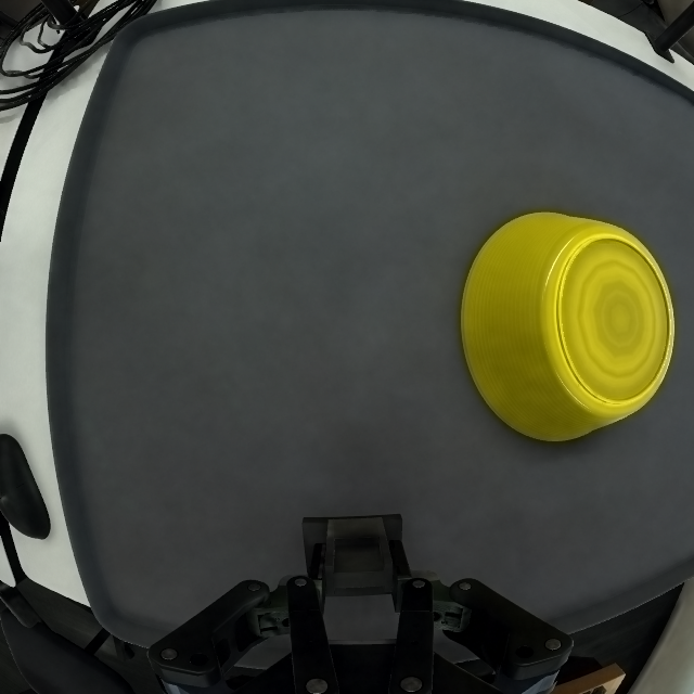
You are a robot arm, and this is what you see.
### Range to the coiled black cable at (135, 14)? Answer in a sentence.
The depth at the coiled black cable at (135, 14) is 23.1 cm.

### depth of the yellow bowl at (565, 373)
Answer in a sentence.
Measured from the camera, the yellow bowl at (565, 373) is 17.4 cm away.

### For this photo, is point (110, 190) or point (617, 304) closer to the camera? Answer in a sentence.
Depth-wise, of point (110, 190) and point (617, 304), the nearer is point (617, 304).

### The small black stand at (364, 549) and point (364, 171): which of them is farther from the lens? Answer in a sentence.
Seen from the camera, of the small black stand at (364, 549) and point (364, 171) the further one is point (364, 171).

